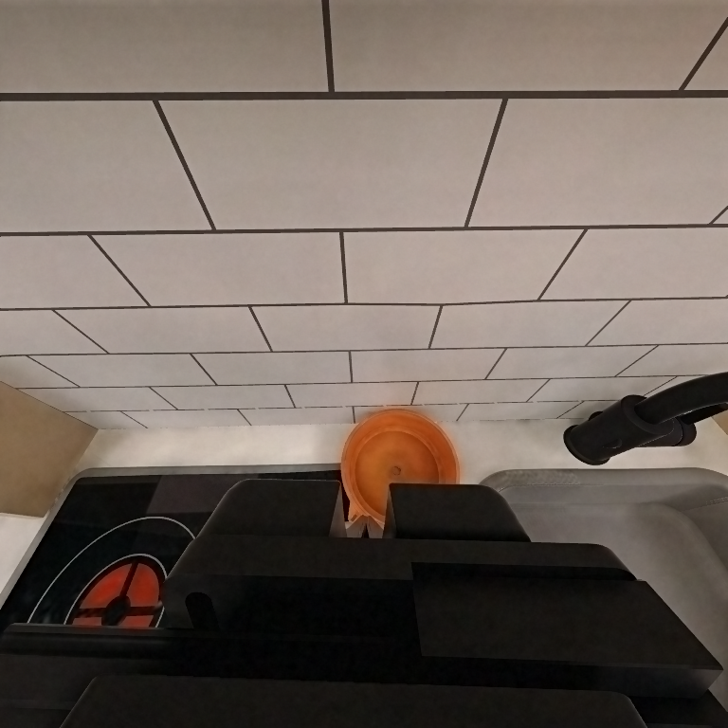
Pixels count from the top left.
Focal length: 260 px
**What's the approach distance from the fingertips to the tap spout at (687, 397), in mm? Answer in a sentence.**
Depth-wise, along the approach, the tap spout at (687, 397) lies in front of the fingers by 39 millimeters.

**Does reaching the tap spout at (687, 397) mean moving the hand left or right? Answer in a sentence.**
To bring the tool in line with the tap spout at (687, 397), nudge it right.

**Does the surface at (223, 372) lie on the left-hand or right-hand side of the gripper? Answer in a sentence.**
Relative to my fingers, the surface at (223, 372) is on my left.

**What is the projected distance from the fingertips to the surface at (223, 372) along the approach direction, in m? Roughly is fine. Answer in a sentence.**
The fingertips would draw even with the surface at (223, 372) after a forward move of 0.06 meters.

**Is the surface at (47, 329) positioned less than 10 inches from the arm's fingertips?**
Yes

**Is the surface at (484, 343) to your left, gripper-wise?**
No

